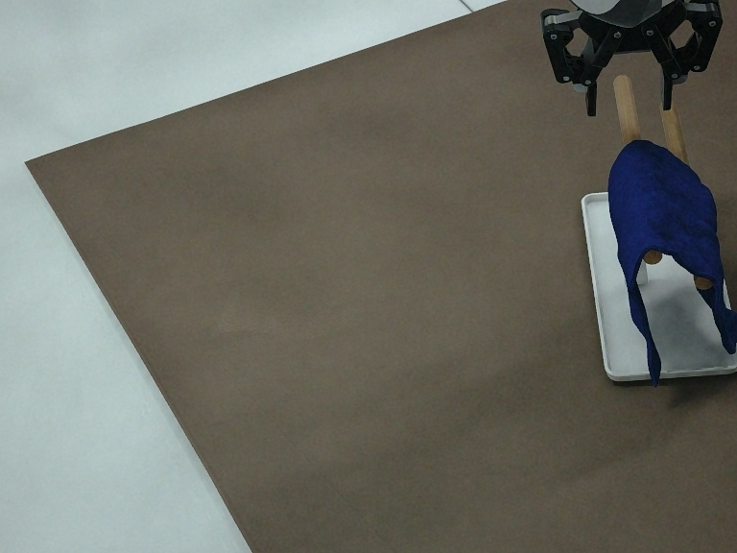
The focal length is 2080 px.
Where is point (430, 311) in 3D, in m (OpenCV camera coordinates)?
(0.053, 0.030, 1.765)

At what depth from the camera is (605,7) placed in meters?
1.391

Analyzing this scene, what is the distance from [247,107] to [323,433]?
477mm

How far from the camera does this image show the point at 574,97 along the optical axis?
198.3 centimetres

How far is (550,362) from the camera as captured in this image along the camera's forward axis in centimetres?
170.0

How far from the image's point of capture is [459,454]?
1.627 metres

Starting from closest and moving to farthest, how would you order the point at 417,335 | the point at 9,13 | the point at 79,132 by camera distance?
the point at 417,335
the point at 79,132
the point at 9,13

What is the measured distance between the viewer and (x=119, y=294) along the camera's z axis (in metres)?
1.825

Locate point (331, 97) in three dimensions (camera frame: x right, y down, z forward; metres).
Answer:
(-0.036, -0.174, 2.027)

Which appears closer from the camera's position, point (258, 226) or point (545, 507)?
point (545, 507)

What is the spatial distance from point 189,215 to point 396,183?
192 millimetres

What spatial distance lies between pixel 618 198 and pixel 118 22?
2.360 ft

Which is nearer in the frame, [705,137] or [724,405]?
[724,405]

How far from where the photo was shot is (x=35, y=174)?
1.982m

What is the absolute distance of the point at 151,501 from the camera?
162.6 centimetres

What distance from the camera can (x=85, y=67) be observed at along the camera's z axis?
211.9 cm

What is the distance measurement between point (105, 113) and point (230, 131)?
0.452ft
